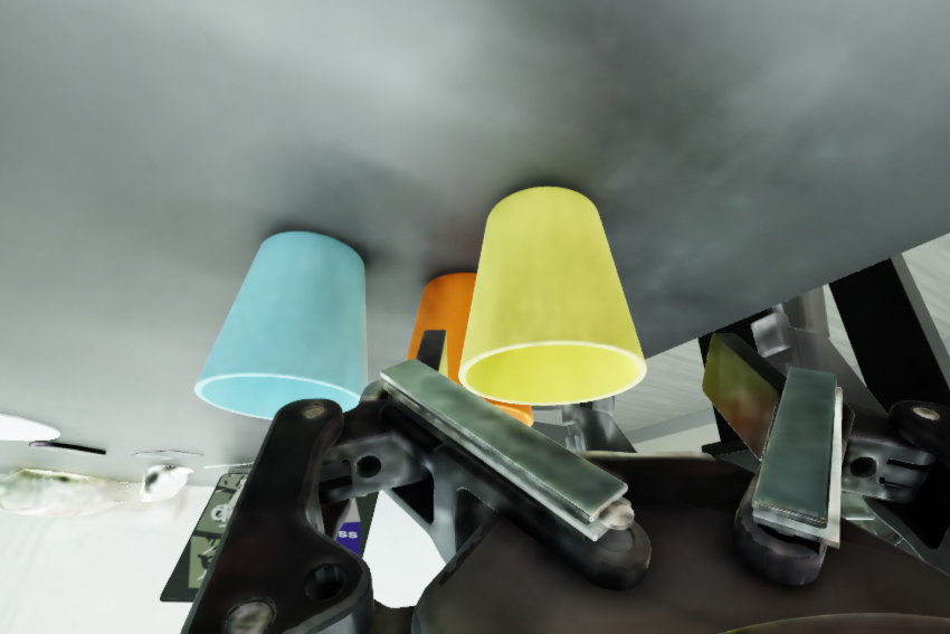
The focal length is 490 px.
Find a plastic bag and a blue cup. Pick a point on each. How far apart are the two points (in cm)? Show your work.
Plastic bag: at (21, 498), depth ≈ 85.8 cm
Blue cup: at (272, 327), depth ≈ 21.6 cm
Difference across the image ≈ 79.3 cm
Depth difference = 85.8 - 21.6 = 64.2 cm
Distance = sqrt(difference across the image^2 + depth difference^2) = sqrt(79.3^2 + 64.2^2) = 102.0 cm
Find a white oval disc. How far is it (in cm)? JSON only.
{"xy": [11, 424], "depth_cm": 59.1}
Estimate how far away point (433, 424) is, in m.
0.10
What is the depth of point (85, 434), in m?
0.65
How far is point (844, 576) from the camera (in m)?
0.07
